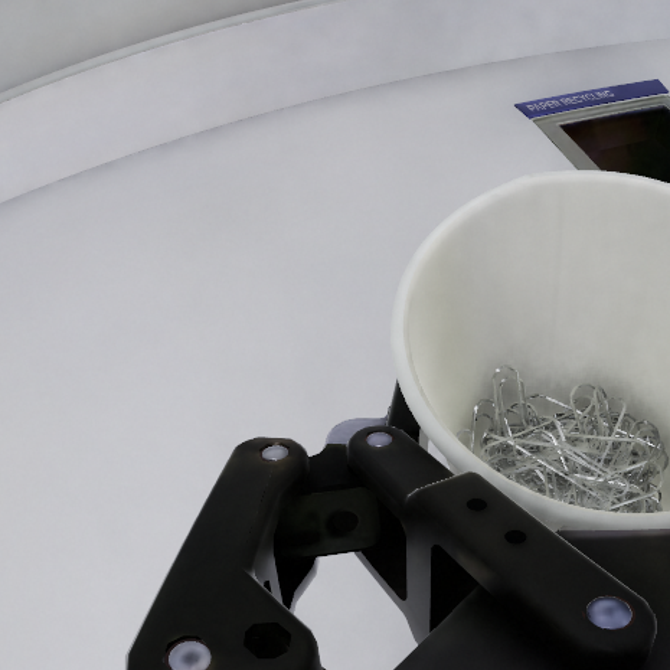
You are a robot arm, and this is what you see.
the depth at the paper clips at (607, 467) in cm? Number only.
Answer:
17.0
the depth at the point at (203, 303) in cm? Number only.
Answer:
45.5
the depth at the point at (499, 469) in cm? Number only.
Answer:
18.5
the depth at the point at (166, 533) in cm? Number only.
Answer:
35.0
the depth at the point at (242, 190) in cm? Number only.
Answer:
53.0
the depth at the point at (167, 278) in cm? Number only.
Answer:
47.6
